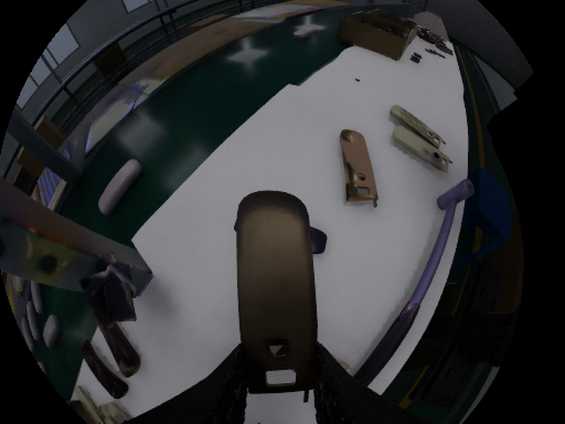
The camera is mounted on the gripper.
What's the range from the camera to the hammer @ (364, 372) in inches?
5.1
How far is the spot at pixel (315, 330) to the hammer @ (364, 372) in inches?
4.9
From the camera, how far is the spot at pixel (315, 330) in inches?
3.1
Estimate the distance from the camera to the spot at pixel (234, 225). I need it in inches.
8.1
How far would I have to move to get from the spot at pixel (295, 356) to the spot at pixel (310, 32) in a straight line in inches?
26.1
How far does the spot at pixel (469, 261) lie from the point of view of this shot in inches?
26.9
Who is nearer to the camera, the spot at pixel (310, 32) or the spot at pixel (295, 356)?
spot at pixel (295, 356)
